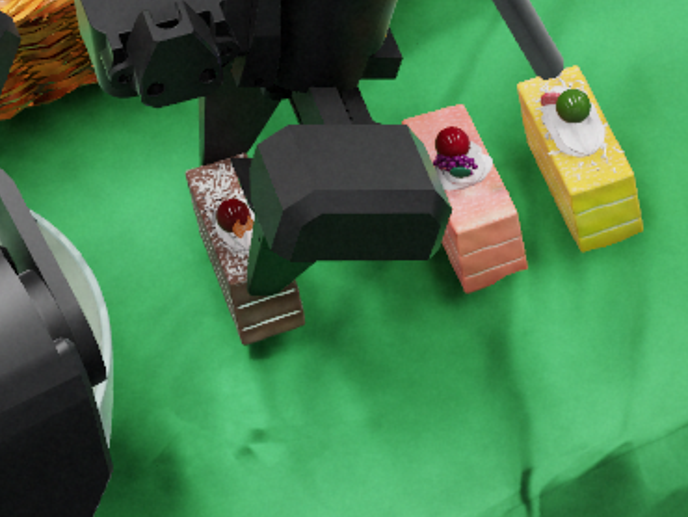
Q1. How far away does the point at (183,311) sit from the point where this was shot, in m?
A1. 1.74 meters

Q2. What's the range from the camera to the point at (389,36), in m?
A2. 1.65 meters

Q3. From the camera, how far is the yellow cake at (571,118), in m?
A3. 1.71 meters

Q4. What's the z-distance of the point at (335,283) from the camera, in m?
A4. 1.74 meters

